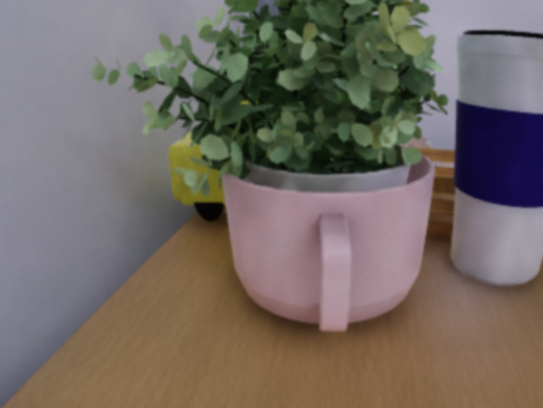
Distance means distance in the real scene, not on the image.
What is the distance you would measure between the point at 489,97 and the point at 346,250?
136 mm

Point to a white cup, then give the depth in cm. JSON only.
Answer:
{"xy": [500, 146], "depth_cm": 22.2}

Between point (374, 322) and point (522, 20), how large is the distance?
0.58 metres

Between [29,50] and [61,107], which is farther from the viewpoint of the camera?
[61,107]

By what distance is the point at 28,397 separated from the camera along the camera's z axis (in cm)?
17.1

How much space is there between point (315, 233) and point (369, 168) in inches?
1.85

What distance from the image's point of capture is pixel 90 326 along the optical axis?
0.760 ft

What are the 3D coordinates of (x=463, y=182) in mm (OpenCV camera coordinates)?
(123, -13, 255)

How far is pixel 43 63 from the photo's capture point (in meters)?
0.24

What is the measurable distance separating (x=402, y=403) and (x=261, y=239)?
105 millimetres

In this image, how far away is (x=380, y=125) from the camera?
181 mm

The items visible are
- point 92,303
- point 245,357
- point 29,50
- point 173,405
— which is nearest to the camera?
point 173,405

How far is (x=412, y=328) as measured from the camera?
0.22 metres

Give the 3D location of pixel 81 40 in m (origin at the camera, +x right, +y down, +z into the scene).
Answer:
(-0.142, -0.120, 0.280)

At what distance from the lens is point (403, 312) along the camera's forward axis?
9.39 inches

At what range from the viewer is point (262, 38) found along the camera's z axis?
195mm

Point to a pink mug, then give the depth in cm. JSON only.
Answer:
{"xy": [286, 271], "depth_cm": 21.1}

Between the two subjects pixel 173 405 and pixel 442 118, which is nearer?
pixel 173 405

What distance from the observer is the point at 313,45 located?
0.554 ft

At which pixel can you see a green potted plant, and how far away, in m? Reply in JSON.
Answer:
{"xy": [304, 128], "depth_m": 0.199}
